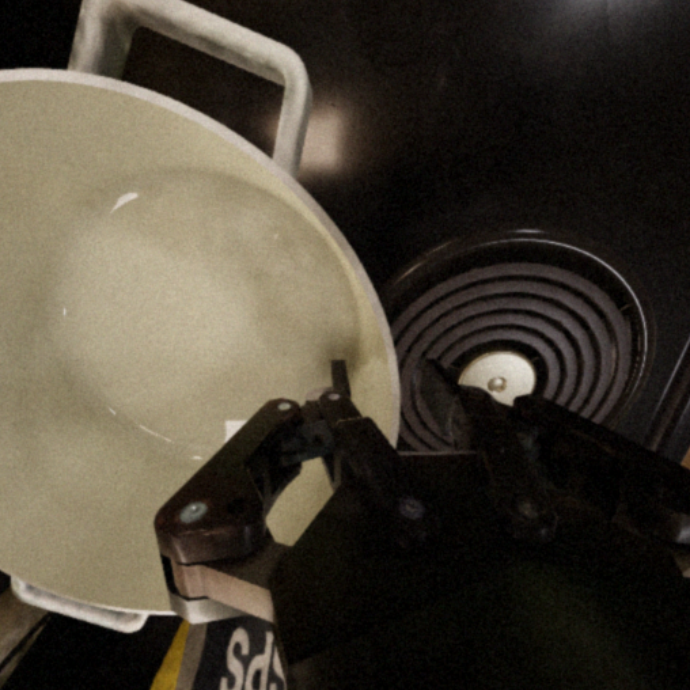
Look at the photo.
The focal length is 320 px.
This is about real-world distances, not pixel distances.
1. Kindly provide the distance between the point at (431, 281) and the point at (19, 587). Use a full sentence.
The distance separating the point at (431, 281) and the point at (19, 587) is roughly 312 mm.
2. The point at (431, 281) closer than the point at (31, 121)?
No
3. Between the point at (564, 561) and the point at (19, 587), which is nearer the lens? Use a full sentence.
Between the point at (19, 587) and the point at (564, 561), the lens is nearest to the point at (564, 561).
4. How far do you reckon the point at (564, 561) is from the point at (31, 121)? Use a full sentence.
As the crow flies, the point at (564, 561) to the point at (31, 121) is 214 mm.
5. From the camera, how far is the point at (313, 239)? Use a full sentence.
The image puts the point at (313, 239) at a depth of 205 mm.
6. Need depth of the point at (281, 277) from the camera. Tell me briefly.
The point at (281, 277) is at a depth of 217 mm.
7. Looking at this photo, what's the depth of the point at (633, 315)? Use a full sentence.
The distance from the camera to the point at (633, 315) is 232 mm.
